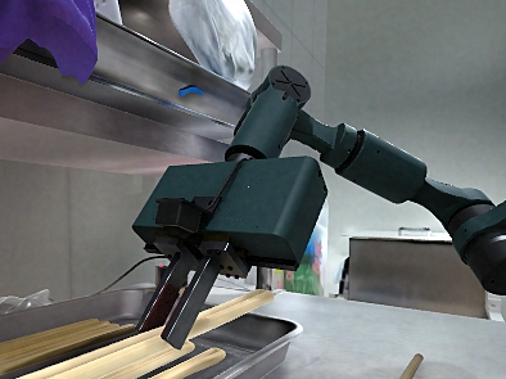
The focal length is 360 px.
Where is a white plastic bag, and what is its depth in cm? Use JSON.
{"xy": [226, 21], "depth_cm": 44.1}
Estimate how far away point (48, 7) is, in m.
0.214
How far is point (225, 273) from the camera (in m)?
0.281
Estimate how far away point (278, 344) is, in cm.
38.0
